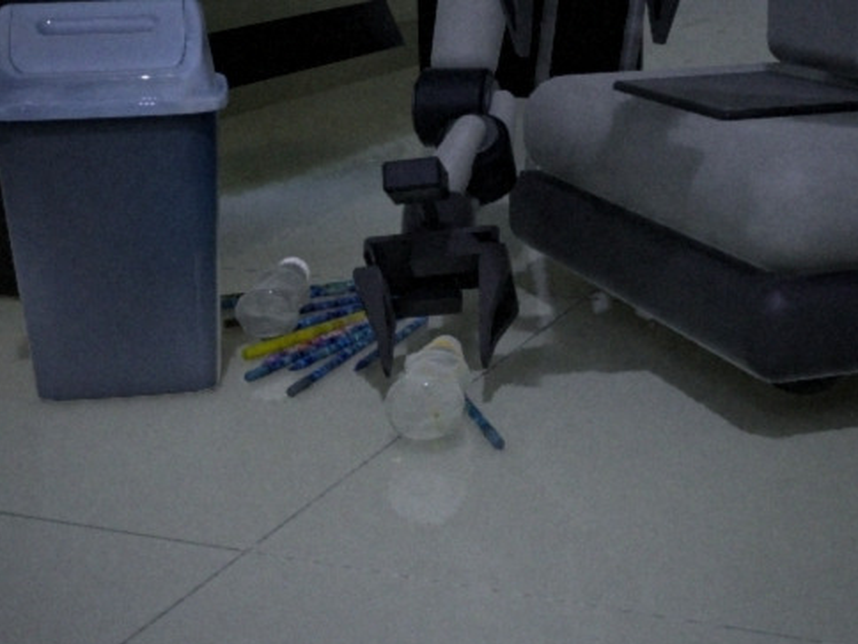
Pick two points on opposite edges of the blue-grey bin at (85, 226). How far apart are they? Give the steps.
Real size: about 15.2 cm
Opposite edges: (3, 200), (219, 200)
Size in pixels = 219 - 3 = 216 px
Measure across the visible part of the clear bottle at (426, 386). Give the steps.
Real size: about 4.4 cm
Opposite edges: (402, 379), (464, 397)
Size in pixels = sqrt((464 - 402)^2 + (397 - 379)^2) = 65 px
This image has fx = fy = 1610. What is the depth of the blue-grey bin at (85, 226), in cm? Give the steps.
Depth = focal length * real size / size in pixels = 1610 * 15.2 / 216 = 113.3 cm
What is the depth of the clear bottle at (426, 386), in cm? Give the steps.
Depth = focal length * real size / size in pixels = 1610 * 4.4 / 65 = 109.0 cm
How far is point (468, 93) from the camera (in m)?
1.266
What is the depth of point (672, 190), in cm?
114.8
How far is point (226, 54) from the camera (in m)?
2.271
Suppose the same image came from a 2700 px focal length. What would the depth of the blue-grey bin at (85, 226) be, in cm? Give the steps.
Depth = focal length * real size / size in pixels = 2700 * 15.2 / 216 = 190.0 cm
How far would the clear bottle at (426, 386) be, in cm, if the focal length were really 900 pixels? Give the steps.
Depth = focal length * real size / size in pixels = 900 * 4.4 / 65 = 60.9 cm
